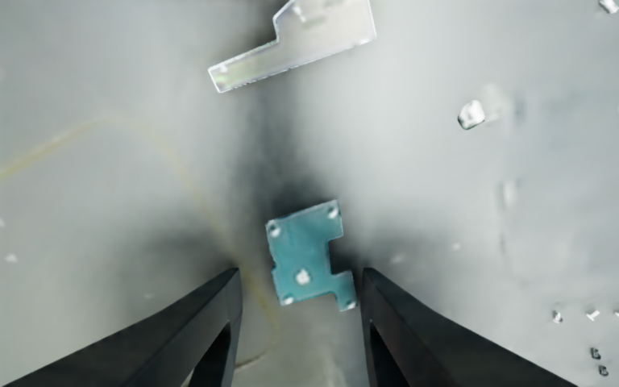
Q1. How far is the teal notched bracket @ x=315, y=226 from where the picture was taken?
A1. 8.9 cm.

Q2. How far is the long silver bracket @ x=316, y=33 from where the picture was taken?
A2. 7.5 cm.

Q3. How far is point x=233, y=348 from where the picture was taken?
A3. 8.8 cm.

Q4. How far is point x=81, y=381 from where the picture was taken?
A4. 4.1 cm.

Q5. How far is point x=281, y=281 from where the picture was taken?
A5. 9.6 cm.

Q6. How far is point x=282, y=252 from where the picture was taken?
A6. 9.2 cm.

